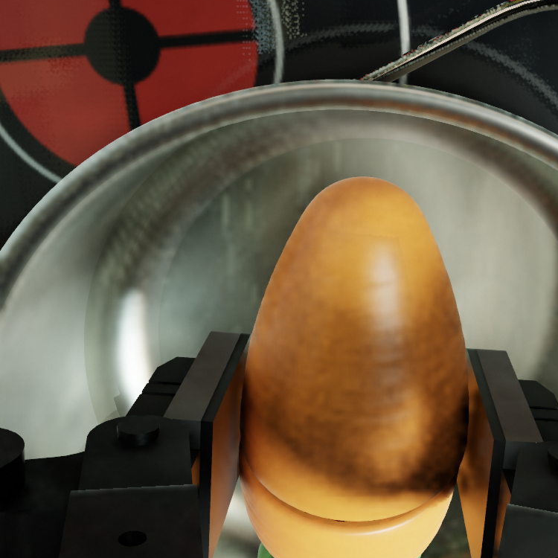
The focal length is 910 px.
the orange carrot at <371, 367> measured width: 1.2 inches
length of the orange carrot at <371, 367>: 2.0 inches
